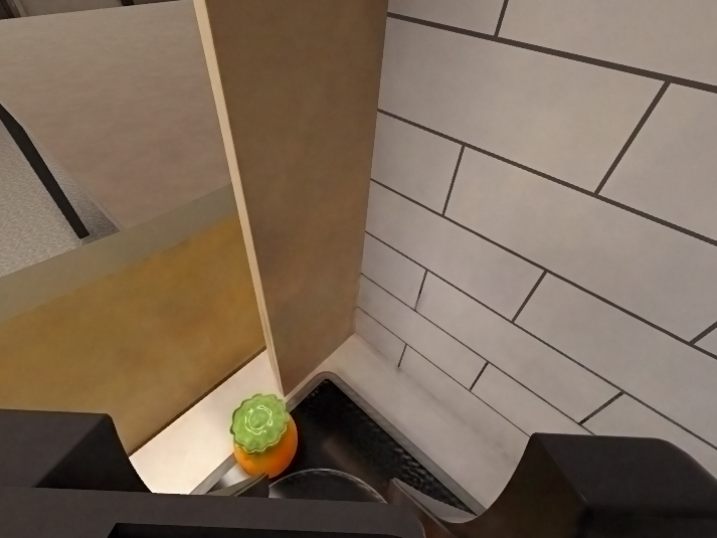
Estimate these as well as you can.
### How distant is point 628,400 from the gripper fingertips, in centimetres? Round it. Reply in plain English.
Point 628,400 sits 13 centimetres from the gripper's fingertips.

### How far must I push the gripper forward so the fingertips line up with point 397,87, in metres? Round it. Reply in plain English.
Along where the gripper points, the separation between its tips and point 397,87 is 0.06 metres.

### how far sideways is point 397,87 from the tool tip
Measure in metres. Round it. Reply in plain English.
The off-center distance of point 397,87 from the gripper centerline is 0.03 metres right.

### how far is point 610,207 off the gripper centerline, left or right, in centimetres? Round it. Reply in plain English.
For the fingers to line up with point 610,207, the hand should shift 9 centimetres right.

